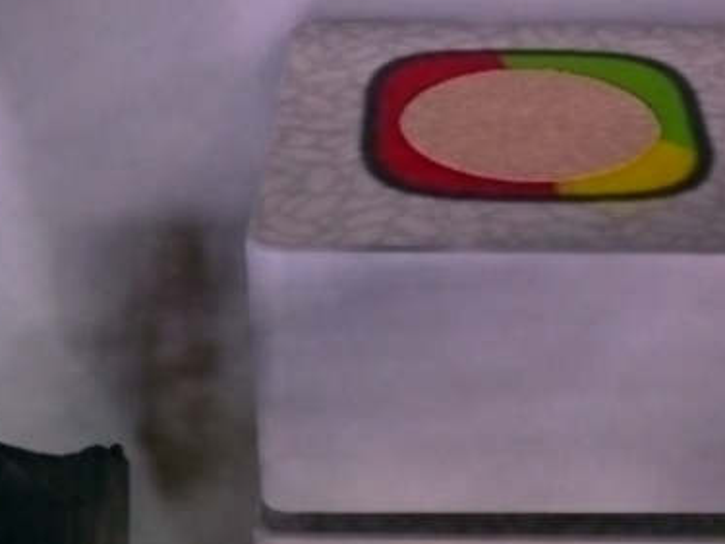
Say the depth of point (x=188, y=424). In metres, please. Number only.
0.154

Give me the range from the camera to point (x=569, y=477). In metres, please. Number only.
0.110

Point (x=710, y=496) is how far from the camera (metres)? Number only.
0.110

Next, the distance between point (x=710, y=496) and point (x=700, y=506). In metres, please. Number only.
0.001

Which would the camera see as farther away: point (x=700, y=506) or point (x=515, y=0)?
point (x=515, y=0)

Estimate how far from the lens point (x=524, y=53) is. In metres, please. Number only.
0.127

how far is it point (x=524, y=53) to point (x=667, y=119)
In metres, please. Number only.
0.015

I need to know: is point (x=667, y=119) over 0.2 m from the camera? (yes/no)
no

